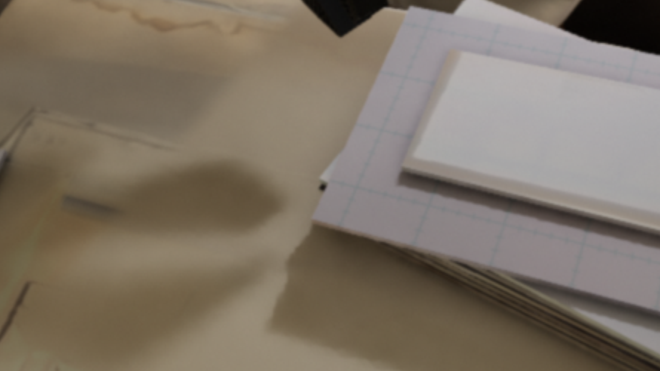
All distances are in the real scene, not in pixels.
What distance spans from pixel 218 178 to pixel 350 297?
0.142m

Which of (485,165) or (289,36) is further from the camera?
(289,36)

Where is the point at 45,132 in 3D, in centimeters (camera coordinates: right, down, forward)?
(-22.0, -4.1, 78.1)

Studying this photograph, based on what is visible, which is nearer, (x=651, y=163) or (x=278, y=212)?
(x=651, y=163)

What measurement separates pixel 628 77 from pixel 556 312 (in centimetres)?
17.9

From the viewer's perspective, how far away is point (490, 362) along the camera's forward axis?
628 mm

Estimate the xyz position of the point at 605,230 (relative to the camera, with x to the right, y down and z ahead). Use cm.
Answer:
(17.0, 2.8, 61.6)

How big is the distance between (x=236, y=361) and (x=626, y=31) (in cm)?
125.1

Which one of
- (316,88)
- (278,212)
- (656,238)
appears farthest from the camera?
(316,88)

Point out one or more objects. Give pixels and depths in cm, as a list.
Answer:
- small white board [490,101]: 67.7 cm

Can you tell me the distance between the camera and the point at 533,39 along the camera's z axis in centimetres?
71.4

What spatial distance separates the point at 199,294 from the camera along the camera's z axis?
68.1 centimetres

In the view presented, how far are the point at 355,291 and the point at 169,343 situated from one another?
4.97 inches

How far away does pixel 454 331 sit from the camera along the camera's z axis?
64.3 centimetres

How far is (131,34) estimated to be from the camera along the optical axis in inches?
32.69

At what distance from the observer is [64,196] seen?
743 millimetres

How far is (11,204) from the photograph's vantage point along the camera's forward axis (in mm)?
745

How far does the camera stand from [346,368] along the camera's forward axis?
637 mm
